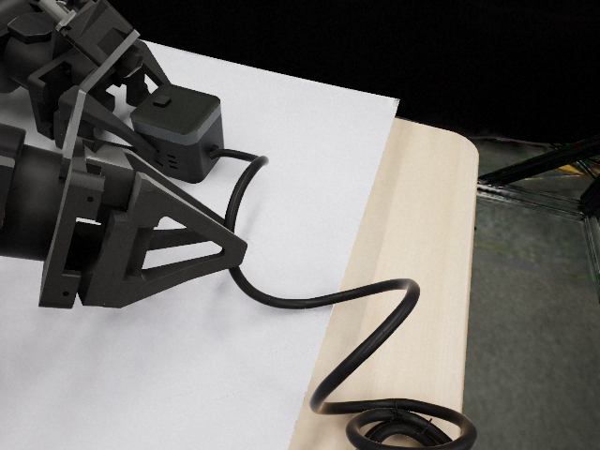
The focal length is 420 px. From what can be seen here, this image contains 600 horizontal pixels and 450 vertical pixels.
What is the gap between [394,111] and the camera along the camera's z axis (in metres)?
0.466

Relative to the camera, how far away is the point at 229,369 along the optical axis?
27.3 cm

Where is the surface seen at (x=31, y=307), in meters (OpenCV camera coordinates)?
(-0.188, 0.057, 0.292)

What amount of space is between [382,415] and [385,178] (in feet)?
0.786

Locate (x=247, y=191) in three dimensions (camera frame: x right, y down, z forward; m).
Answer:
(-0.048, -0.030, 0.376)

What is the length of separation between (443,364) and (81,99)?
28.4 cm

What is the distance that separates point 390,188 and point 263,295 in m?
0.196

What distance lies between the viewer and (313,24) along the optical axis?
135.6 centimetres

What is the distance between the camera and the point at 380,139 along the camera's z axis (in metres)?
0.434

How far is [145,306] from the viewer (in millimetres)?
298

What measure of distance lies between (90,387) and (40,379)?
3.2 centimetres

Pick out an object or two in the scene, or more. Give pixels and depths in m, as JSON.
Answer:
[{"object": "black cube power socket", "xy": [177, 113], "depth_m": 0.349}]

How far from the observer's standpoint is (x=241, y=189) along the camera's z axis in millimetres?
265

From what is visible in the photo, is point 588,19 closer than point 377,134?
No

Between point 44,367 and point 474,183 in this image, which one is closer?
point 44,367

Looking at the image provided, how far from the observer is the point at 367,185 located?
0.390m

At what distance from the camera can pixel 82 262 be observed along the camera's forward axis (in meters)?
0.217

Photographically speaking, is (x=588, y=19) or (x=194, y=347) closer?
(x=194, y=347)
